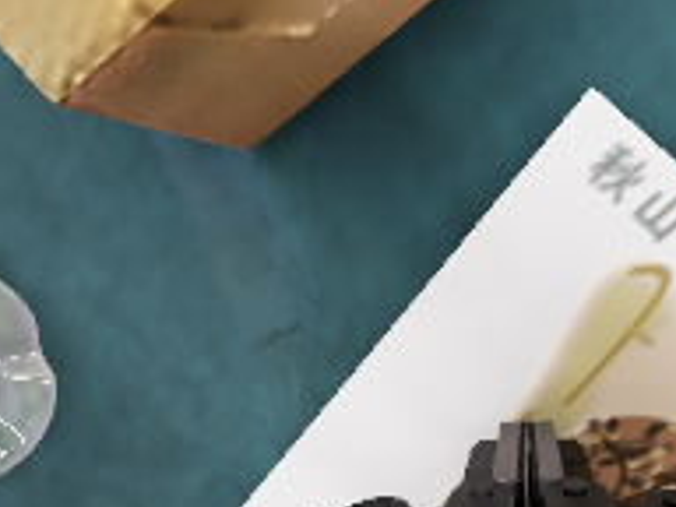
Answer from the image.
Determine whether the surface at (195,177) is positioned at a distance of less than 7.8 centimetres from the camera. (Y/N)
N
The surface at (15,114) nearer to the lens than the surface at (410,244)? (Y/N)
N
The surface at (568,93) is how far from the camera? Reply in plain English.
About 13.8 centimetres from the camera.
The surface at (103,420): more than 8 centimetres from the lens or not? (Y/N)
Y
depth of the surface at (202,382)
Reply in plain English.
The surface at (202,382) sits about 17.1 centimetres away.
What distance separates the surface at (15,177) from the camera? Reply in plain English.
It's roughly 17.9 centimetres from the lens.
Measure the surface at (202,382) to the surface at (410,244), straight line. Reply in plain English.
Roughly 6.5 centimetres.
